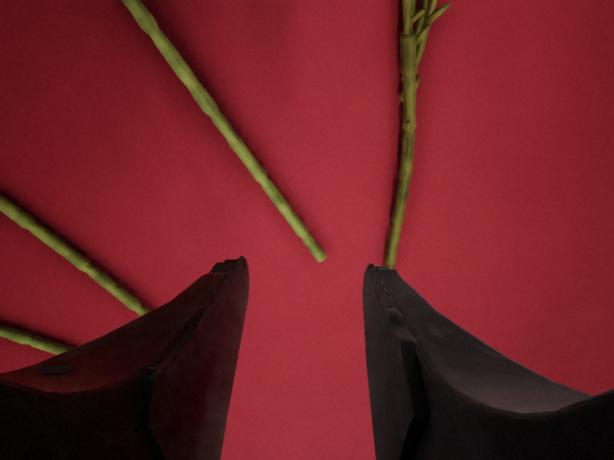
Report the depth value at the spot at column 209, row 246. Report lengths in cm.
27.8 centimetres

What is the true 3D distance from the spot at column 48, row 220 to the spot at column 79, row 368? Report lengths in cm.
20.9 centimetres

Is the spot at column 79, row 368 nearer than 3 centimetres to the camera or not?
no

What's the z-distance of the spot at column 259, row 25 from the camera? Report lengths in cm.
22.4 centimetres

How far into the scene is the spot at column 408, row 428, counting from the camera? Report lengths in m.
0.083 metres

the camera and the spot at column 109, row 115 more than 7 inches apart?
yes

